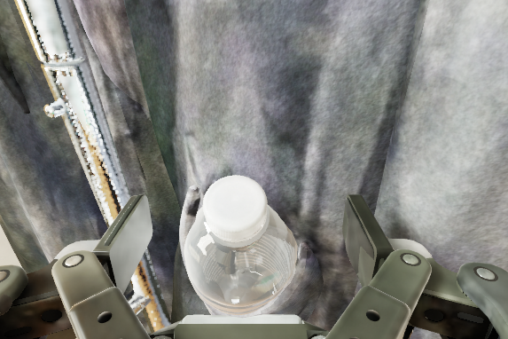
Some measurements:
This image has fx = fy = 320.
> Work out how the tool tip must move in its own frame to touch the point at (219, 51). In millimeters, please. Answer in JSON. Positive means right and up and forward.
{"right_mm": -12, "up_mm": 64, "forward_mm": 17}
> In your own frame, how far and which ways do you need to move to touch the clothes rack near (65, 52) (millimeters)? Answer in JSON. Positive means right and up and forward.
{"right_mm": -96, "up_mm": 60, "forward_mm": 47}
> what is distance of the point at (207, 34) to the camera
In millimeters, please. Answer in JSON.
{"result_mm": 137}
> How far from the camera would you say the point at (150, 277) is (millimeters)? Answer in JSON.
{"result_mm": 294}
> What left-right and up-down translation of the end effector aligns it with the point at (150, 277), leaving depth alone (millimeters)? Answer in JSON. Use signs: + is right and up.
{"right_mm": -94, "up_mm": -139}
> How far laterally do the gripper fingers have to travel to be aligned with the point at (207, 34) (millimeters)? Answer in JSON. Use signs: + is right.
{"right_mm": -17}
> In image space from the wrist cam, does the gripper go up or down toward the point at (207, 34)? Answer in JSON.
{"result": "up"}
